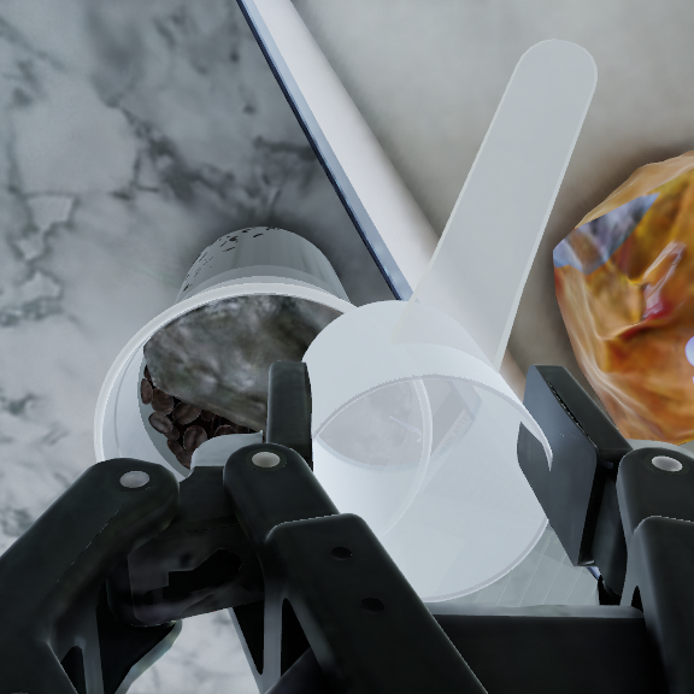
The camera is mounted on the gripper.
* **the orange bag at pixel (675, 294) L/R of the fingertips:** right
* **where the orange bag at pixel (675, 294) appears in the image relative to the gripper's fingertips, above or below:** above
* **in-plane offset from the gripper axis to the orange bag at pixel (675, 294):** 107mm to the right, 17mm down
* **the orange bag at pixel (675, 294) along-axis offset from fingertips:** 118mm
